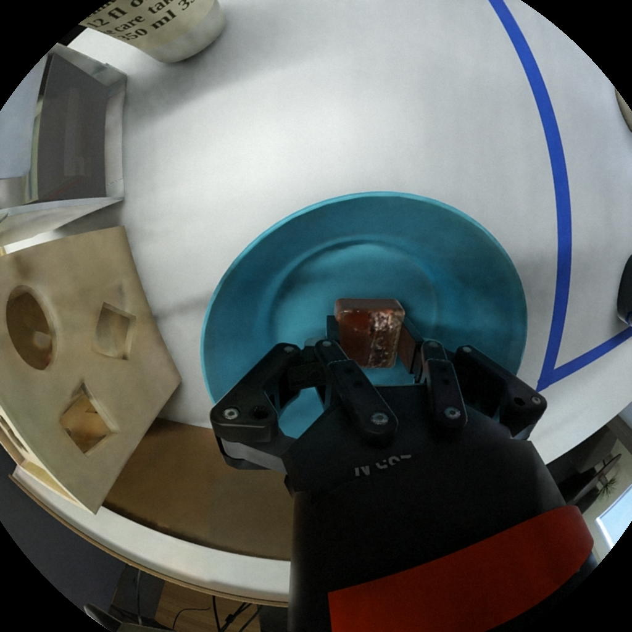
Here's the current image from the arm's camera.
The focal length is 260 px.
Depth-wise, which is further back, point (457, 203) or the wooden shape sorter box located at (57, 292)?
Point (457, 203).
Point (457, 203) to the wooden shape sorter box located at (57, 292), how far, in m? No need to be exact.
Approximately 0.25 meters.
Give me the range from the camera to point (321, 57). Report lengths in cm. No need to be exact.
Approximately 11 centimeters.
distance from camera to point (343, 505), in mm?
Approximately 41 millimeters.
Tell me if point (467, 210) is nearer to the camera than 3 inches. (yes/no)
No.
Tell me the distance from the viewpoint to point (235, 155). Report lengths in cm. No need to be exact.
Approximately 14 centimeters.
